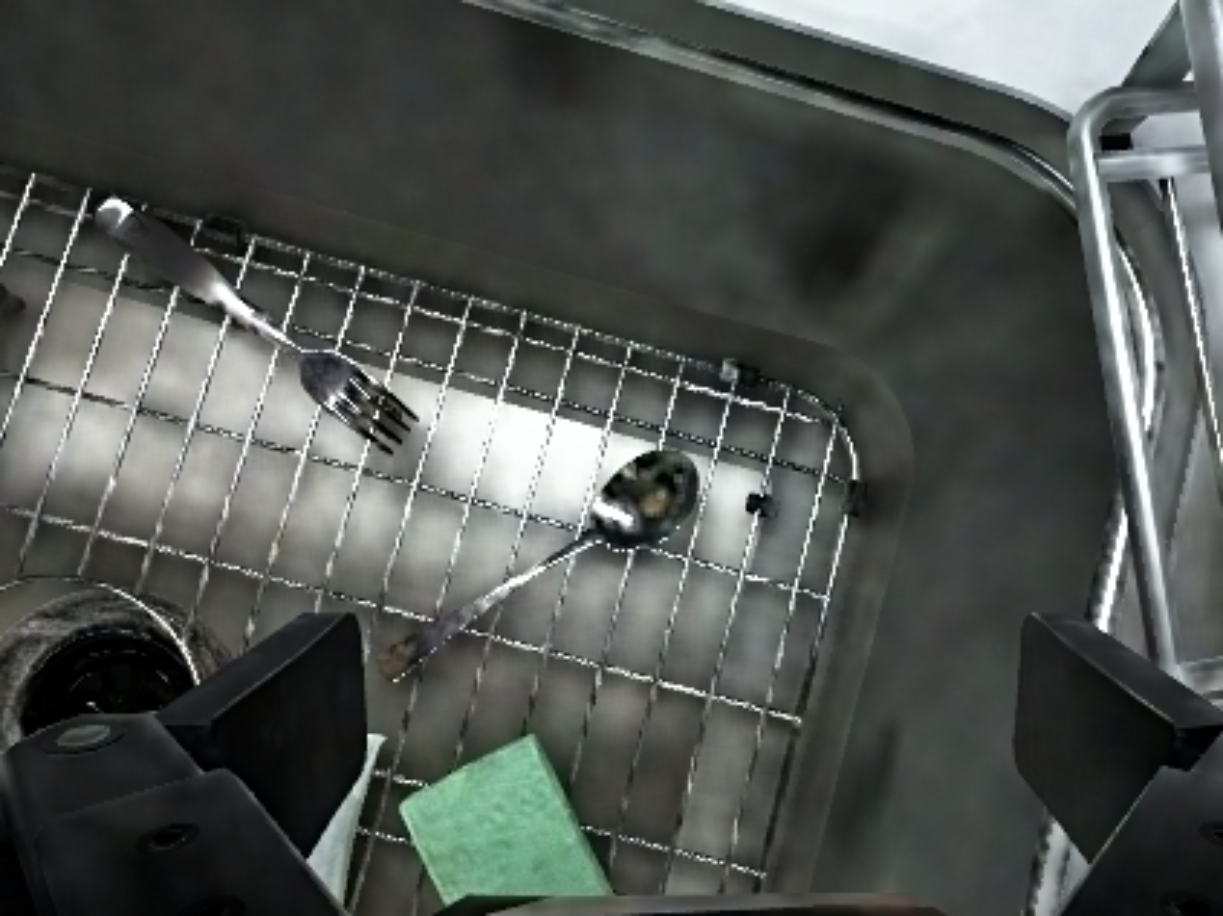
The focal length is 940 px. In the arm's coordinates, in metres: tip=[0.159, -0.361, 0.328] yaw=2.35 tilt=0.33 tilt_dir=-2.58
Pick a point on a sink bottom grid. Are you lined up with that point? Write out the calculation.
Sink bottom grid: at (756, 507)
Where the gripper would land: (633, 632)
Offset right in the picture ≈ 0.058 m
Offset up in the picture ≈ 0.060 m
Picture right, in the arm's axes = (cos(yaw), sin(yaw)) = (cos(2.35), sin(2.35)) = (-0.703, 0.711)
Picture up, in the arm's axes = (-sin(yaw), cos(yaw)) = (-0.711, -0.703)
Move = offset right * picture right + offset up * picture up = 0.058 * (-0.703, 0.711) + 0.060 * (-0.711, -0.703) = (-0.083, -0.001) m
Goal = tip + move = (0.159, -0.361) + (-0.083, -0.001) = (0.076, -0.362) m
Distance to move = sqrt((-0.083)^2 + (-0.001)^2) = 0.083 m
Lined up (within 0.02 m)? 0.083 >= 0.02, so no
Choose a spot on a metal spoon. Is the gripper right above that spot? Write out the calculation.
Metal spoon: at (649, 510)
Where the gripper would land: (633, 632)
Offset right in the picture ≈ 0.007 m
Offset up in the picture ≈ 0.058 m
Picture right, in the arm's axes = (cos(yaw), sin(yaw)) = (cos(2.35), sin(2.35)) = (-0.703, 0.711)
Picture up, in the arm's axes = (-sin(yaw), cos(yaw)) = (-0.711, -0.703)
Move = offset right * picture right + offset up * picture up = 0.007 * (-0.703, 0.711) + 0.058 * (-0.711, -0.703) = (-0.046, -0.036) m
Goal = tip + move = (0.159, -0.361) + (-0.046, -0.036) = (0.113, -0.397) m
Distance to move = sqrt((-0.046)^2 + (-0.036)^2) = 0.058 m
Lined up (within 0.02 m)? 0.058 >= 0.02, so no
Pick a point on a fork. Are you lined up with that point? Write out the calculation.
Fork: at (137, 229)
Where the gripper would land: (633, 632)
Offset right in the picture ≈ -0.237 m
Offset up in the picture ≈ 0.191 m
Picture right, in the arm's axes = (cos(yaw), sin(yaw)) = (cos(2.35), sin(2.35)) = (-0.703, 0.711)
Picture up, in the arm's axes = (-sin(yaw), cos(yaw)) = (-0.711, -0.703)
Move = offset right * picture right + offset up * picture up = -0.237 * (-0.703, 0.711) + 0.191 * (-0.711, -0.703) = (0.031, -0.303) m
Goal = tip + move = (0.159, -0.361) + (0.031, -0.303) = (0.190, -0.664) m
Distance to move = sqrt(0.031^2 + (-0.303)^2) = 0.305 m
Lined up (within 0.02 m)? 0.305 >= 0.02, so no
